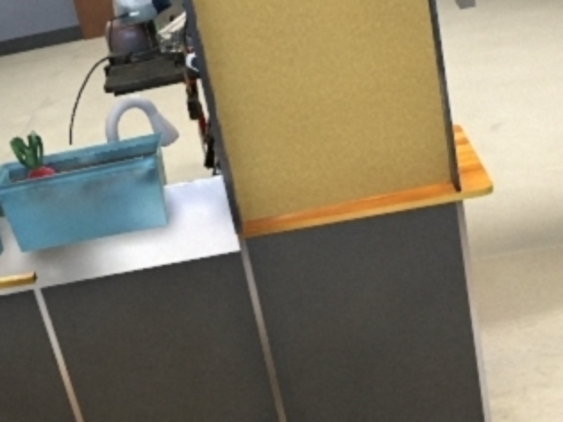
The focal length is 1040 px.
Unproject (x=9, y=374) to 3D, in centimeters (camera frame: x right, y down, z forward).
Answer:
(-45.2, 27.2, 170.4)

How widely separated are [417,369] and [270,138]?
0.460 m

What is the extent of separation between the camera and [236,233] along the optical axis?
160.7cm

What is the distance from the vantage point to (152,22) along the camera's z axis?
7.033 ft

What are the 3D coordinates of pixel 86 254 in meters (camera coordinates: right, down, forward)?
(-0.305, 0.068, 1.616)

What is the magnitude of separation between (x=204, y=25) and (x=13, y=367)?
25.60 inches

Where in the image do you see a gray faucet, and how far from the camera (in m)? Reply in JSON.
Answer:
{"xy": [111, 135], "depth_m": 1.614}

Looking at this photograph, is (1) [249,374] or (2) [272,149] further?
(1) [249,374]

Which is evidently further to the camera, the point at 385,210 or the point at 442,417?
the point at 442,417

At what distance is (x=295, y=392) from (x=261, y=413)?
71mm

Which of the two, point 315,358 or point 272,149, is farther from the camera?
point 315,358

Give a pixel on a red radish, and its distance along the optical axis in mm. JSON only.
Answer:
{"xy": [33, 160], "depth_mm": 1537}

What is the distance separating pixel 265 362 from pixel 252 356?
0.075 ft

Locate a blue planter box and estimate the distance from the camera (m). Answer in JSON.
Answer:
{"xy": [113, 186], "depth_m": 1.537}

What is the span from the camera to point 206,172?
137.48 inches

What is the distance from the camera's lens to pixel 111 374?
1.710 m

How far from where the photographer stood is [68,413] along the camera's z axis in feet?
5.704

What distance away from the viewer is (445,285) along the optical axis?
1662mm

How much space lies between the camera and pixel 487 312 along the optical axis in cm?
236.9

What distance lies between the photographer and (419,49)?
1538 millimetres
